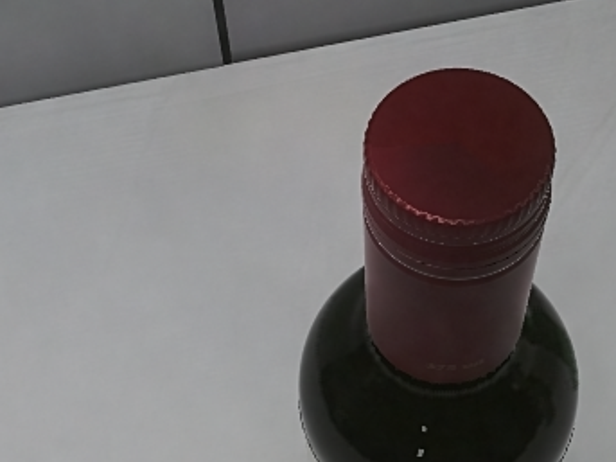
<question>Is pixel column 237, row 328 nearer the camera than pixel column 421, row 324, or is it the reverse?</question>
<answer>Pixel column 421, row 324</answer>
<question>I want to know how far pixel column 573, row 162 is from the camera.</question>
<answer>45.9 cm</answer>
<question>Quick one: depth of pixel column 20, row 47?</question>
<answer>45.9 cm</answer>
